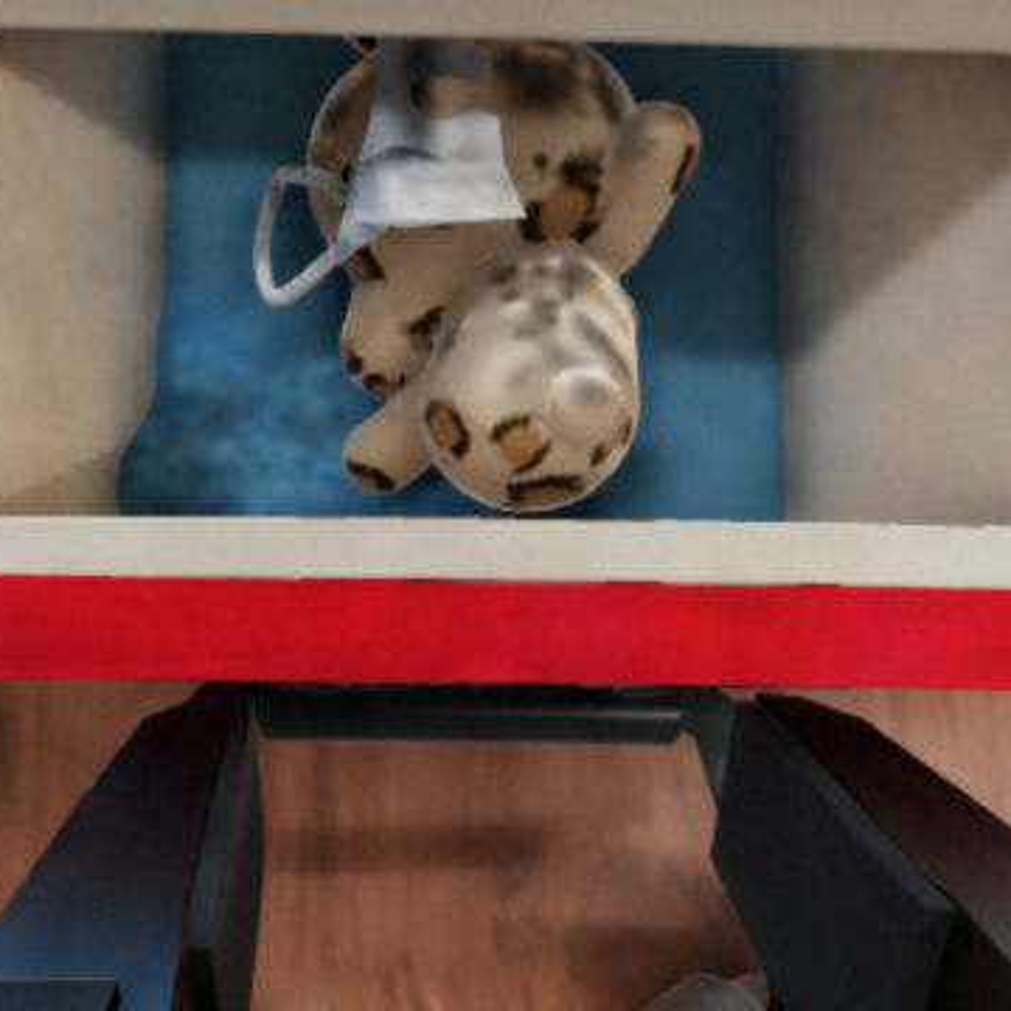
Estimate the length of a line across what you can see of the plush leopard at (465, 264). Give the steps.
Real span ≈ 4.9 cm
Edges: (258, 217), (634, 304)
Apparent span = √((634 - 258)² + (304 - 217)²) = 386 px
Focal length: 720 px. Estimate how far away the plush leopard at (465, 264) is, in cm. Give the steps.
Depth = focal length × real span / apparent span = 720 × 4.9 / 386 = 9.1 cm
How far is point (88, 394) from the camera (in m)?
0.092
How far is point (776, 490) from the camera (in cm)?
11.2
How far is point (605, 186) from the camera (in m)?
0.087
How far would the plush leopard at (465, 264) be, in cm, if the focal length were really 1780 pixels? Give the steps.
Depth = focal length × real span / apparent span = 1780 × 4.9 / 386 = 22.6 cm
